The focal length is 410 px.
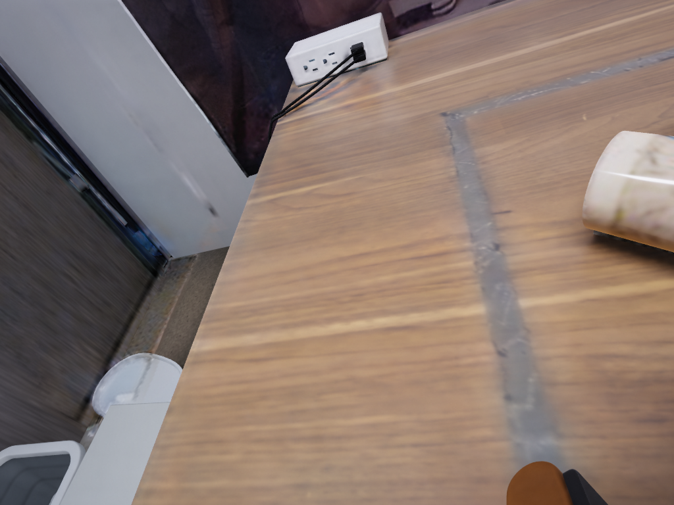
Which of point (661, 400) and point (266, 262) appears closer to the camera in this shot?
point (661, 400)

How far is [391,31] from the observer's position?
62.3cm

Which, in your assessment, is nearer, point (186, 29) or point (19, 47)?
point (186, 29)

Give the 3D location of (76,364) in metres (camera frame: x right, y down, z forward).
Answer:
(-0.915, 0.395, 1.454)

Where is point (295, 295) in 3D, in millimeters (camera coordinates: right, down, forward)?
(-31, 32, 310)

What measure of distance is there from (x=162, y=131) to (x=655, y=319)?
1.635m

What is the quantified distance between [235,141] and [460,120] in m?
0.464

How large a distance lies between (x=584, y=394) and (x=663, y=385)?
33mm

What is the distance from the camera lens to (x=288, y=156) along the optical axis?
47.3cm

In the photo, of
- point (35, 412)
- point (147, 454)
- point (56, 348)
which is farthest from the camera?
point (56, 348)

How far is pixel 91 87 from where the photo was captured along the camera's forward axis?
56.59 inches

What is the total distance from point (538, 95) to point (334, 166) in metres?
0.204

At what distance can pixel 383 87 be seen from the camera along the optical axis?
518 millimetres

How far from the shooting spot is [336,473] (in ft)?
0.689

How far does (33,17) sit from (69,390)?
3.975 feet

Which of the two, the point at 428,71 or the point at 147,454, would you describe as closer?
the point at 428,71

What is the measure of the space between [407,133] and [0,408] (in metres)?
1.435

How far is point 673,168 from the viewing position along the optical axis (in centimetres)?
20.0

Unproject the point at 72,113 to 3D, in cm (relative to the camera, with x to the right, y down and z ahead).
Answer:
(-96.9, -50.9, 151.2)

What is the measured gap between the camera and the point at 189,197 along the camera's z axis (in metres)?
1.755

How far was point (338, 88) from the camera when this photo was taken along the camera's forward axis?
56.5cm

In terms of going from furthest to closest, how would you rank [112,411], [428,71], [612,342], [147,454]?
[112,411]
[147,454]
[428,71]
[612,342]

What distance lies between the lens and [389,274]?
0.293m
